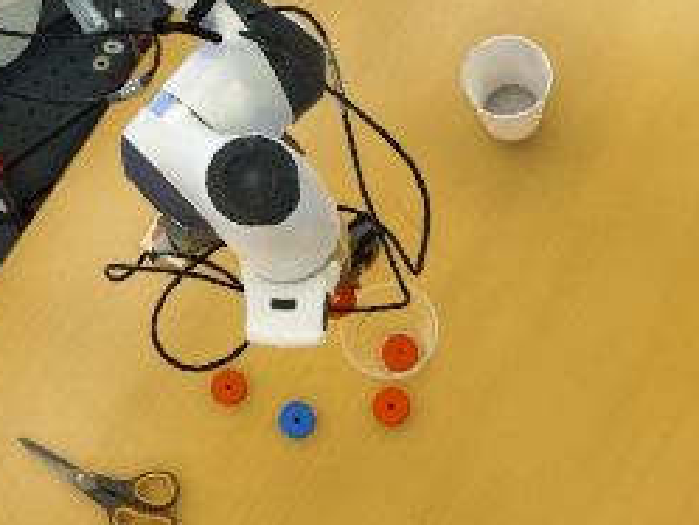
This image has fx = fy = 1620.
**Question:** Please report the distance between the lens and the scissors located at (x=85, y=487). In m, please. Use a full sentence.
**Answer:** The estimated depth of the scissors located at (x=85, y=487) from the camera is 1.67 m.

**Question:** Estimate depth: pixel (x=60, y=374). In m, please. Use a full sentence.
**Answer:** The range from the camera to pixel (x=60, y=374) is 1.71 m.

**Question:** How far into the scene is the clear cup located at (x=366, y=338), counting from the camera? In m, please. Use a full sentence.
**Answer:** The image puts the clear cup located at (x=366, y=338) at a depth of 1.63 m.

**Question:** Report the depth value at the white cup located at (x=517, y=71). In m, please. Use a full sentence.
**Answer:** The distance from the camera to the white cup located at (x=517, y=71) is 1.69 m.

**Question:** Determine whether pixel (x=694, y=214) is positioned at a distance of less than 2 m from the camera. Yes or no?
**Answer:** Yes

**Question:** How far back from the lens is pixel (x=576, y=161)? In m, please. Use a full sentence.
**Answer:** From the viewpoint of this photo, pixel (x=576, y=161) is 1.69 m away.

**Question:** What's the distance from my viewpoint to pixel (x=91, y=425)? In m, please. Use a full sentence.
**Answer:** The distance between the lens and pixel (x=91, y=425) is 1.69 m.

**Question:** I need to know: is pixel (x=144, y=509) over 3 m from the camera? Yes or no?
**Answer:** No

